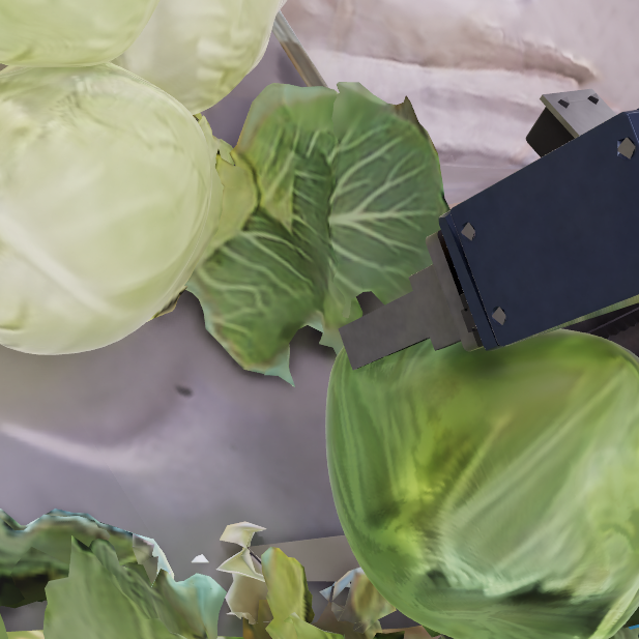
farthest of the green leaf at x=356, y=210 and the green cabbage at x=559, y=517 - the green leaf
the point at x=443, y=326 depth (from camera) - 36 cm
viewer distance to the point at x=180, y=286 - 55 cm
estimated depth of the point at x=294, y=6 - 79 cm
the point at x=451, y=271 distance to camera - 32 cm
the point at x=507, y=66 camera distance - 82 cm
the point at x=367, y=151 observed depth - 63 cm
